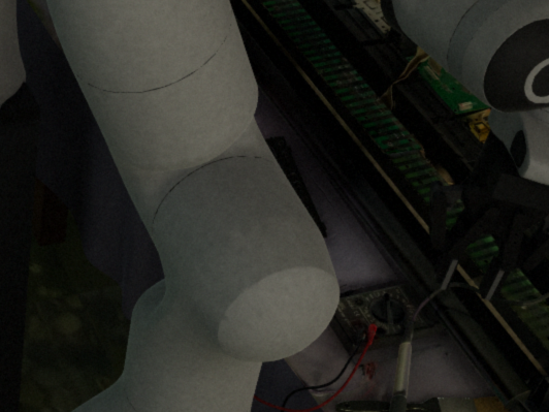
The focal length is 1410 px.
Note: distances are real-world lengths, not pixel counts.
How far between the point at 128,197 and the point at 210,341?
2.356 feet

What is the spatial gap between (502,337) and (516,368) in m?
0.04

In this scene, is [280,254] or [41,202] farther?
[41,202]

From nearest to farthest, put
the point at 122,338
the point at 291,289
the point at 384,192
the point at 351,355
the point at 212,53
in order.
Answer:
the point at 212,53 < the point at 291,289 < the point at 351,355 < the point at 384,192 < the point at 122,338

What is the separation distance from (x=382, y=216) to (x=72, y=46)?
726 millimetres

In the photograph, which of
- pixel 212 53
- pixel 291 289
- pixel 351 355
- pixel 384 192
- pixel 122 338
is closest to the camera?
pixel 212 53

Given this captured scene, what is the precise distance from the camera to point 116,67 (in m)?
0.85

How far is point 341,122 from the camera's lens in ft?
5.49

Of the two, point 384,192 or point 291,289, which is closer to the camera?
point 291,289

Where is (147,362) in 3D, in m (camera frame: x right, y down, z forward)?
(-0.099, 0.122, 1.104)

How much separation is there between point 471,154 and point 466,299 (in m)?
0.22

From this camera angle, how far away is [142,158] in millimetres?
924

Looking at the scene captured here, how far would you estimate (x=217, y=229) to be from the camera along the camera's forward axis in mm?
973

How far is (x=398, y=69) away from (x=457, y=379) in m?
0.46

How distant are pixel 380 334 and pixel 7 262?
0.57m

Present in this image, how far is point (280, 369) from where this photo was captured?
1449 mm

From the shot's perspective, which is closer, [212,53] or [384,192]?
[212,53]

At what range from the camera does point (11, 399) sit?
198.7 cm

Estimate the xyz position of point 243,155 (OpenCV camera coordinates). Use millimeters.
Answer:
(-23, -37, 1020)

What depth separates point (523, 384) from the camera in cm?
138.2

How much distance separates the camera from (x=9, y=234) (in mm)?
1767

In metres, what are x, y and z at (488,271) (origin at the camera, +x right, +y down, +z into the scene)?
(0.201, 0.061, 1.325)

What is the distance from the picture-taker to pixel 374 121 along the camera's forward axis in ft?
5.43
